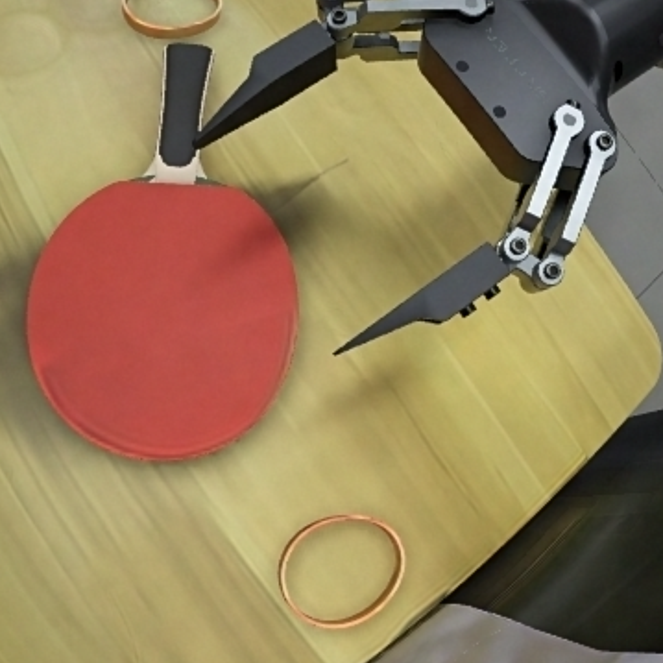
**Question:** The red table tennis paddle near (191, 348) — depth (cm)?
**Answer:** 31.7

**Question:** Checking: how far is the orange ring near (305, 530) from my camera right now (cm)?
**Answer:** 31.1

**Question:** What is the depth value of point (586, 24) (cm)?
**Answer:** 17.2

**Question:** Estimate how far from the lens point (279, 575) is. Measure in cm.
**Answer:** 30.6

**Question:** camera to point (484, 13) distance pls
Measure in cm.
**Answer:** 18.0

